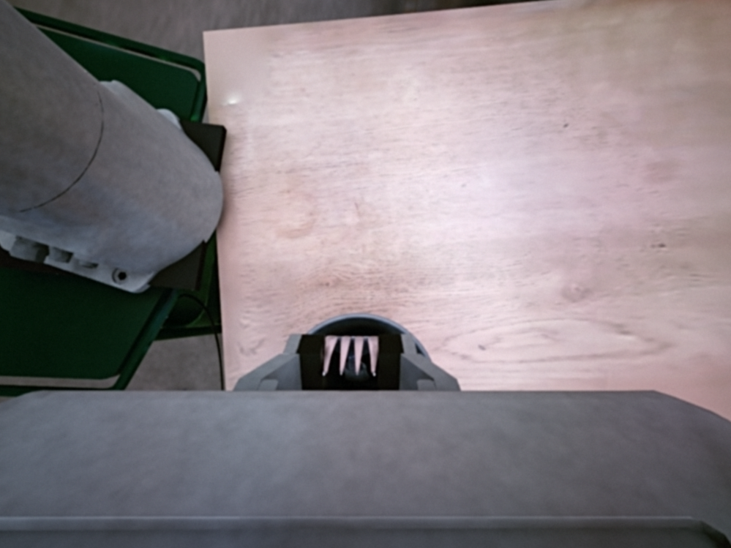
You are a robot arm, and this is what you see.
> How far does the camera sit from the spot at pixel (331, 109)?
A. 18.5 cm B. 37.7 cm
B.
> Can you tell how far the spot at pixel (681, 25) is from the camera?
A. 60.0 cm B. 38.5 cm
B.
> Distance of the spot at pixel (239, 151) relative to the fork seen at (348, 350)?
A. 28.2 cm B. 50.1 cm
A.
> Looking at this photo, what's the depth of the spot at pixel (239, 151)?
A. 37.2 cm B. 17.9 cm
A.
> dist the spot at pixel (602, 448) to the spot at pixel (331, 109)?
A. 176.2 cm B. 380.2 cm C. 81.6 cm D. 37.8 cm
D.
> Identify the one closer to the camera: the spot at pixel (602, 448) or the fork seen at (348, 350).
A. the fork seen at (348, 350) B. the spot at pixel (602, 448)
B.
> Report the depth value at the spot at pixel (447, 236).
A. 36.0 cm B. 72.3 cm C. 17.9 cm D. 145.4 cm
A.
